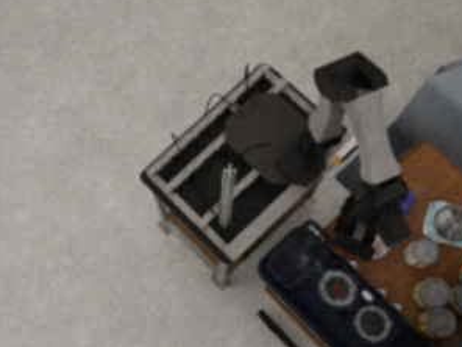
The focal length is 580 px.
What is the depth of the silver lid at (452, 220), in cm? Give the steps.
Actual span ~ 9.8 cm
Edge pixels: (452, 205), (452, 243)
Span in the image = 243 - 205 = 38 px
Depth = focal length * actual span / span in the image = 580 * 9.8 / 38 = 149.6 cm
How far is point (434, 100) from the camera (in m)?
1.541
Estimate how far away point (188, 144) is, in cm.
162.8
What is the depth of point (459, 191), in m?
1.487
